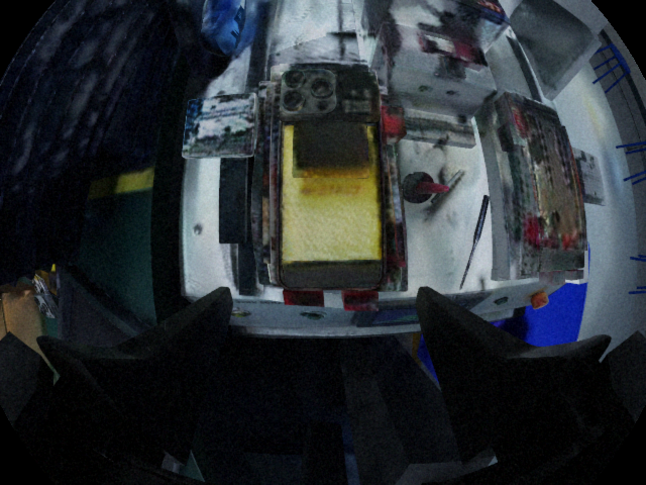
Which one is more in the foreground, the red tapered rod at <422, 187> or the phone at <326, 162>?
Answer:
phone
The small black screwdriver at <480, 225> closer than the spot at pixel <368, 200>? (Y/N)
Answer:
N.
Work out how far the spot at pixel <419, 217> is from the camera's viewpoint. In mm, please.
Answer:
242
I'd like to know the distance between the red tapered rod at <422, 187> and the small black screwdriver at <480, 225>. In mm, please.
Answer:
92
